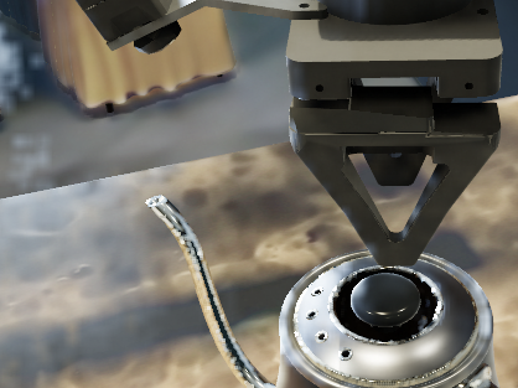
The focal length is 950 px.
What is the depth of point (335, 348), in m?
0.386
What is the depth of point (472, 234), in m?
0.715
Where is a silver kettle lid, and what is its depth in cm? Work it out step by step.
Position in the image: (382, 345)
Endpoints: (293, 315), (478, 329)
Apparent span = √((478 - 293)² + (329 - 315)²) = 186 px
Actual span ≈ 7.8 cm
Depth = focal length · actual span / apparent span = 950 · 7.8 / 186 = 39.8 cm
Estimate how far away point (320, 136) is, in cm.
30.1
